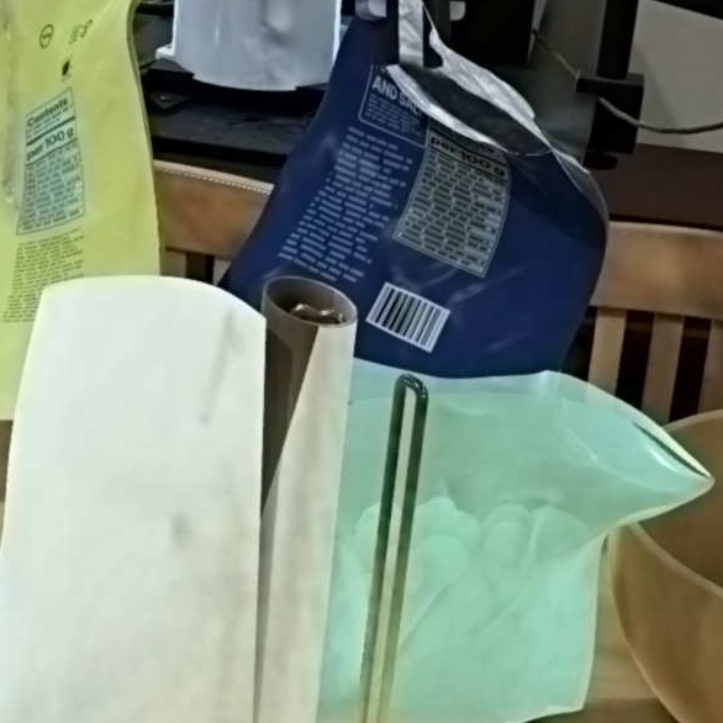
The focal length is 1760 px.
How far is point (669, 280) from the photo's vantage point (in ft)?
4.424

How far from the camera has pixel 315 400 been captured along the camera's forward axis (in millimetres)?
659

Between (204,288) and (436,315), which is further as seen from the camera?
(436,315)

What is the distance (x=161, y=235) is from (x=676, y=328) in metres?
0.492

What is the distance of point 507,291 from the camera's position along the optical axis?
1.044 metres

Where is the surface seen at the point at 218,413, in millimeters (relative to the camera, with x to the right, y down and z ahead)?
(-54, 20, 680)

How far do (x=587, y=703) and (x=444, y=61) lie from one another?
380 mm

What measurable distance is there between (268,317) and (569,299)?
400 mm

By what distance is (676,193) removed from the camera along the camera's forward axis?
2.908 meters

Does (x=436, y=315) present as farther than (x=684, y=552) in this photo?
Yes

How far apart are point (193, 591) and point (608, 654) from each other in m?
0.358

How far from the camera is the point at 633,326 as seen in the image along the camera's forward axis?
2.863 meters

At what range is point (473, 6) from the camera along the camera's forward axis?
1.881 m

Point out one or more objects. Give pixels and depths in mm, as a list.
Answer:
- paper towel roll [201, 464]: 688 mm

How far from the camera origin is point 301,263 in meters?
1.073

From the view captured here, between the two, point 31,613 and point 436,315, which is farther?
point 436,315

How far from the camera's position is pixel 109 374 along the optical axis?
2.313 ft

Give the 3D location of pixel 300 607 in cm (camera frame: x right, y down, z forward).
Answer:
(-2.4, 9.8, 69.8)
